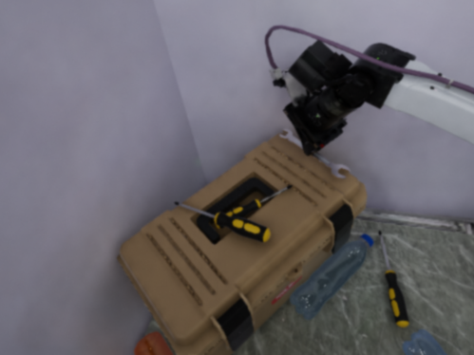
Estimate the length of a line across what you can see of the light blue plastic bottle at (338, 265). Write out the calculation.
Actual size ≈ 21.5 cm
Edges: (296, 312), (364, 238)
Size in the image = √((364 - 296)² + (312 - 238)²) = 100 px
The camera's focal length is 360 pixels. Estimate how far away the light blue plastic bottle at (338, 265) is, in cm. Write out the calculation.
Depth = focal length · actual size / size in the image = 360 · 21.5 / 100 = 77.4 cm
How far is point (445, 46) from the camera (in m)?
0.65
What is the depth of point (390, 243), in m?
0.82
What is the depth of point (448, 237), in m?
0.81
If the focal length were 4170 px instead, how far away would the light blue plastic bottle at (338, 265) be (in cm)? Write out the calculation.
Depth = focal length · actual size / size in the image = 4170 · 21.5 / 100 = 896.5 cm
